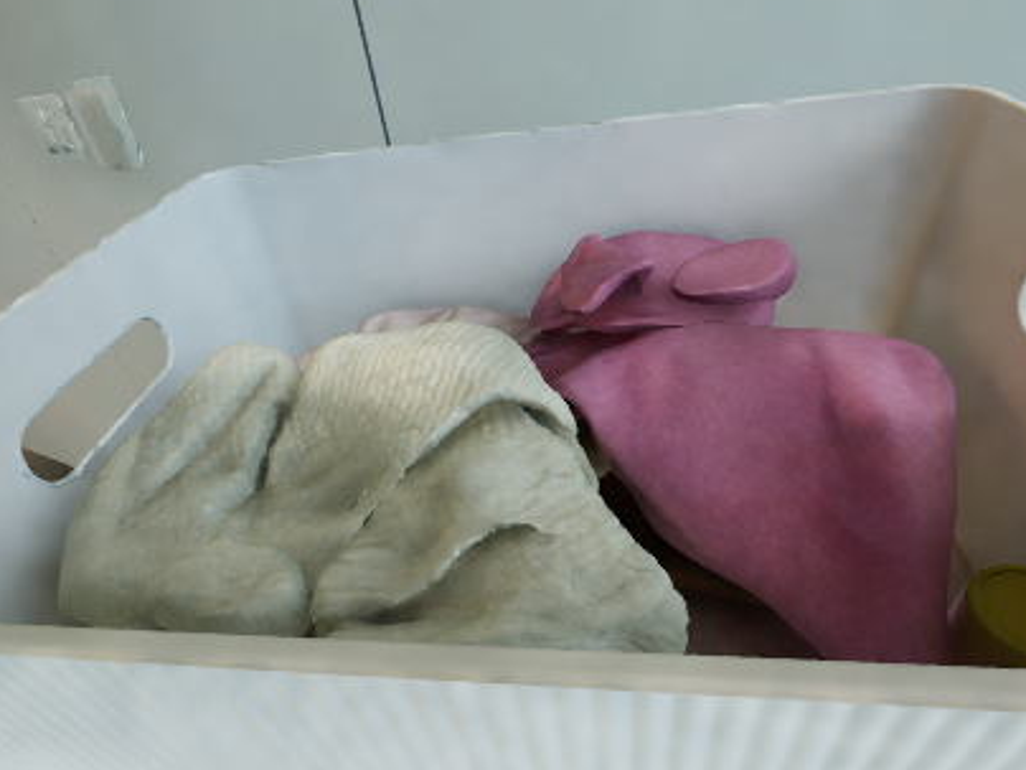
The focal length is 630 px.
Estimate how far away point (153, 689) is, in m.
0.122
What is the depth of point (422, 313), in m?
0.362
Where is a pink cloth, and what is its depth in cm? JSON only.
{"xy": [813, 494], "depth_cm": 21.0}
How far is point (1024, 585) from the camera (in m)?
0.199
